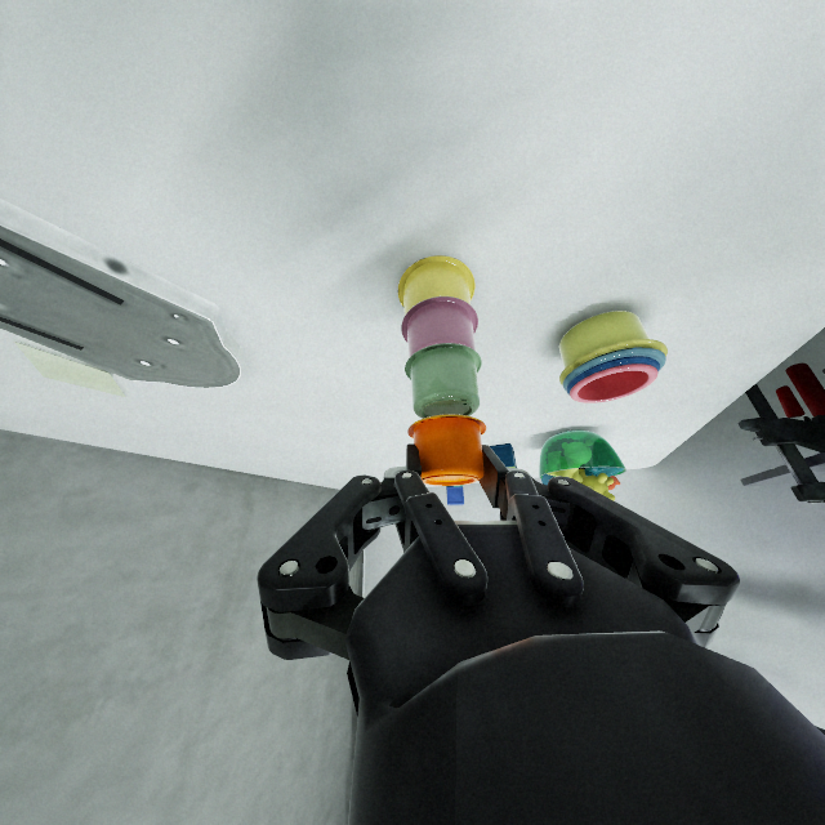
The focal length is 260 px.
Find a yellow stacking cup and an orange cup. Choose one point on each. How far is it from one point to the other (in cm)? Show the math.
Yellow stacking cup: pixel (446, 276), depth ≈ 19.2 cm
Orange cup: pixel (435, 435), depth ≈ 15.0 cm
Offset across the image ≈ 11.3 cm
Depth offset = 19.2 − 15.0 = 4.2 cm
Straight-line distance = √(offset across the image² + depth offset²) = √(11.3² + 4.2²) = 12.1 cm
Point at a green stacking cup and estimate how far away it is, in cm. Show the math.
Location: (445, 391)
Opposite edges: (411, 382), (476, 378)
Span in pixels = √((476 − 411)² + (382 − 378)²) = 65 px
Real span ≈ 4.3 cm
Depth = focal length × real span ÷ span in pixels = 260 × 4.3 ÷ 65 = 17.2 cm
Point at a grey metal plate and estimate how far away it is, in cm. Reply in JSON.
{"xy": [155, 328], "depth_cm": 23.8}
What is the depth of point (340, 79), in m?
0.119
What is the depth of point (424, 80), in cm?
12.0
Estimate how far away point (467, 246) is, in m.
0.190
